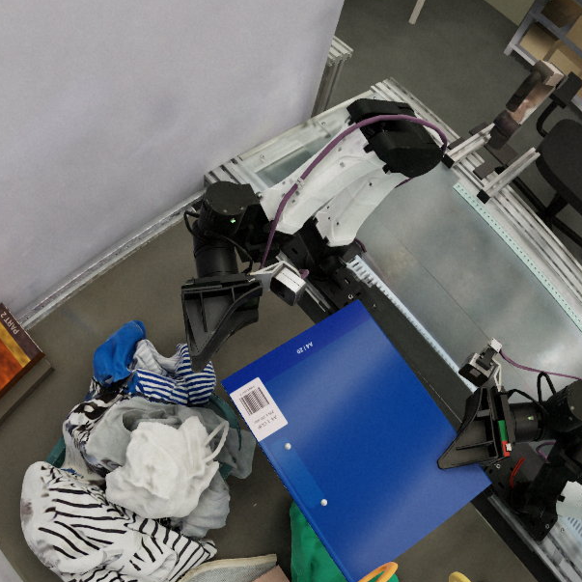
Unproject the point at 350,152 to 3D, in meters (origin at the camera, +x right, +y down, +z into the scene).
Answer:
(0.076, -0.180, 0.625)

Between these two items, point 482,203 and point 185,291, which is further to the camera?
point 482,203

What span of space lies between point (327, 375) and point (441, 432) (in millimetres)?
170

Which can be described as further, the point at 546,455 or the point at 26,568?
the point at 546,455

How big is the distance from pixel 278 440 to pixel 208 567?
30.6cm

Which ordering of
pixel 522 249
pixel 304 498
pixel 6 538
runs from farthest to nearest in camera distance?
1. pixel 522 249
2. pixel 6 538
3. pixel 304 498

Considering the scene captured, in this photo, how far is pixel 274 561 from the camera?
745 mm

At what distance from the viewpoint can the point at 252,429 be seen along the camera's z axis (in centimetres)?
60.6

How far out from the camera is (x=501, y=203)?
1.151 meters

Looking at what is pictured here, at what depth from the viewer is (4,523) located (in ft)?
2.293

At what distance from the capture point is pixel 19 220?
71.9cm

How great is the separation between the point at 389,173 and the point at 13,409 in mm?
738

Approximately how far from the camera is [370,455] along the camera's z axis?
59.5cm

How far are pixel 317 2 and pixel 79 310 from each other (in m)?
0.715

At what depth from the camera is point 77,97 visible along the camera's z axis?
2.050 ft

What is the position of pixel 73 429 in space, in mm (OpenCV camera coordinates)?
(-324, 198, 671)

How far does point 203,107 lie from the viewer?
852 mm
